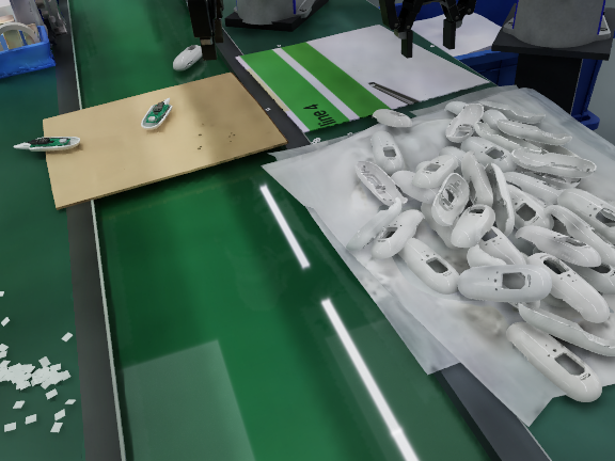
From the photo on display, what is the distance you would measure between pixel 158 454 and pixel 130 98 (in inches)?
28.85

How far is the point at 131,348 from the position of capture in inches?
25.19

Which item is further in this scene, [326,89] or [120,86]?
[120,86]

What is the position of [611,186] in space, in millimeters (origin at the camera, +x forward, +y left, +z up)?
(773, -385, 56)

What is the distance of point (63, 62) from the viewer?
126.9 cm

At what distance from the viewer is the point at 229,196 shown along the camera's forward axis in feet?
2.80

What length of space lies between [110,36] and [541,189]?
1.10 metres

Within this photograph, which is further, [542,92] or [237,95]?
[542,92]

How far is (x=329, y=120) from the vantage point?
96.4 cm

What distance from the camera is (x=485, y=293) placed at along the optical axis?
60.8cm

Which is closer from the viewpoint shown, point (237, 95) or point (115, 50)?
point (237, 95)

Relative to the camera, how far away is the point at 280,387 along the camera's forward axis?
58.7cm

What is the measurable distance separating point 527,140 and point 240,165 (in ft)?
1.38

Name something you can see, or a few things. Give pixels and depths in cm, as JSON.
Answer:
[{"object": "white plastic housing", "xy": [399, 118], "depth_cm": 88.3}, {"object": "large packing sheet", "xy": [423, 352], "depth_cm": 58.1}, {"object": "flat tan board", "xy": [103, 164], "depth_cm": 90.9}]

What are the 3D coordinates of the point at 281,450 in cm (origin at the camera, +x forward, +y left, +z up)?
(53.3, 2.3, -19.7)

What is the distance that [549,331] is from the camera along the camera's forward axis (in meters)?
0.56

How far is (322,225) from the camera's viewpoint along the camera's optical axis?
2.451 feet

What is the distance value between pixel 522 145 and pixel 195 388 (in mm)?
542
